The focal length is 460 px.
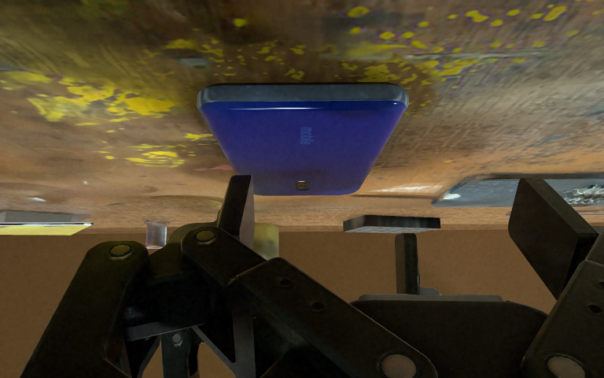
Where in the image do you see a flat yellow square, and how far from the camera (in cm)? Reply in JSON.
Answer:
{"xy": [49, 225], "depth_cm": 45.2}

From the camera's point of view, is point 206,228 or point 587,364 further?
point 206,228

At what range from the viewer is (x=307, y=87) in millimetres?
167

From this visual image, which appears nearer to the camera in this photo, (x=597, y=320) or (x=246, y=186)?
(x=597, y=320)

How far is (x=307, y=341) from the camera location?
0.076 metres

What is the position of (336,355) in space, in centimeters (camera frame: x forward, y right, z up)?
(7.2, 0.5, -2.6)

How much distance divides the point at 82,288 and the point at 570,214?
4.86 inches

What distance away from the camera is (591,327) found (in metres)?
0.077

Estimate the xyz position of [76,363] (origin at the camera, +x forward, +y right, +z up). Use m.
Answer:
(0.075, -0.036, -0.028)

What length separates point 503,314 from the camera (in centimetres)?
9.0

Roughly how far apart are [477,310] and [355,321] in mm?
28

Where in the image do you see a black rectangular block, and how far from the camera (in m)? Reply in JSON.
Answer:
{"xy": [410, 226], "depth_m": 0.494}

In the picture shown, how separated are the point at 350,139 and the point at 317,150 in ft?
0.071

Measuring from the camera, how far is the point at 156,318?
0.108m

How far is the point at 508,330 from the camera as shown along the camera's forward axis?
0.086m

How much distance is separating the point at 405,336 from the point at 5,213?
468mm

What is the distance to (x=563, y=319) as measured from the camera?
7.9cm

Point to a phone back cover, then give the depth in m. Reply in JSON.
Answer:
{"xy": [320, 138], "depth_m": 0.201}

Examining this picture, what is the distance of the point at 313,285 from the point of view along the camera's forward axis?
8.7 cm
